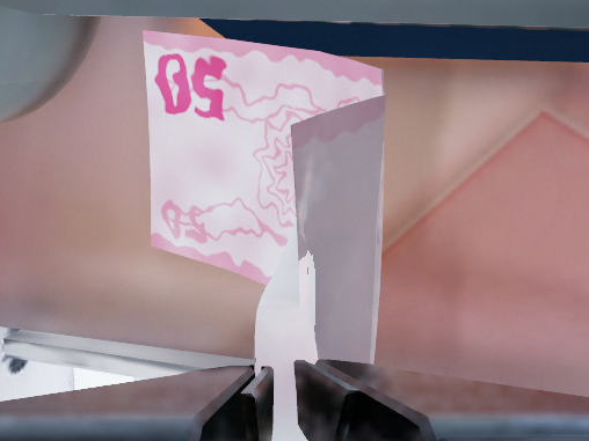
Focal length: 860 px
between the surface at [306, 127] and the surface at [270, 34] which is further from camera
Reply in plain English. The farther one is the surface at [270, 34].
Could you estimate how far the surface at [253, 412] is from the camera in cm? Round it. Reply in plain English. It's roughly 7 centimeters from the lens.
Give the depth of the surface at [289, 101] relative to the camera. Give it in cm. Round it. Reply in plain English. The camera is 21 centimeters from the surface at [289, 101].
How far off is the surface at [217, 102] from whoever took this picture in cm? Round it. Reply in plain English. Its depth is about 23 centimeters.
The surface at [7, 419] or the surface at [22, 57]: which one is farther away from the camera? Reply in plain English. The surface at [22, 57] is deeper.
